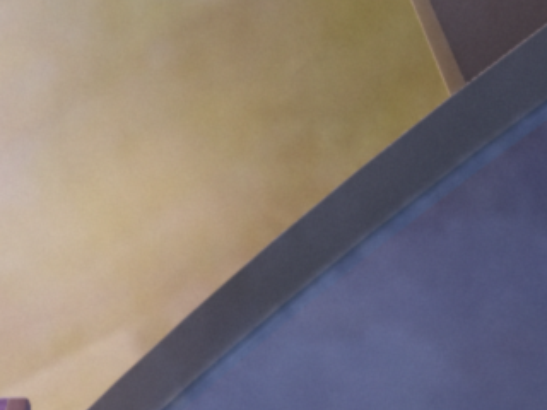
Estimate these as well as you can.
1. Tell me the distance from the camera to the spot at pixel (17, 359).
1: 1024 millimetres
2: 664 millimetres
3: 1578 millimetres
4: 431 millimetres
1
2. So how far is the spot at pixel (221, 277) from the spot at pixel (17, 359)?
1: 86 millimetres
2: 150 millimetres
2
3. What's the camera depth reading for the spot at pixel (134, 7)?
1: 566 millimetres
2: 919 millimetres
2
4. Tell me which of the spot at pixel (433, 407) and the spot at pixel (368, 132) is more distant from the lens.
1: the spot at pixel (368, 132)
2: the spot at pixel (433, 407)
1
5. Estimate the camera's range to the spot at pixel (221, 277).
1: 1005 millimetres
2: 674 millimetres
1
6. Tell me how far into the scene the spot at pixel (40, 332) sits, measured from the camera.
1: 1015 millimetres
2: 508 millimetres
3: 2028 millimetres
1
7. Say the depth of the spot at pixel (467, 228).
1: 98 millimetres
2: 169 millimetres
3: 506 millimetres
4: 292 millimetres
2
